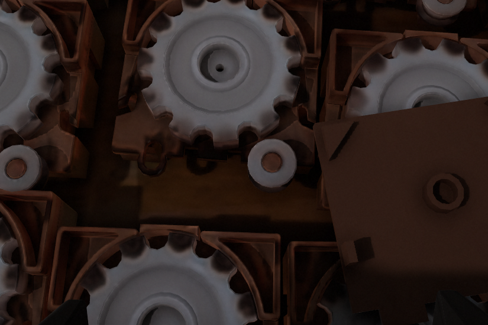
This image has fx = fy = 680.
distance, fingertips to the brown flat cover at (419, 224) - 7.3 centimetres.
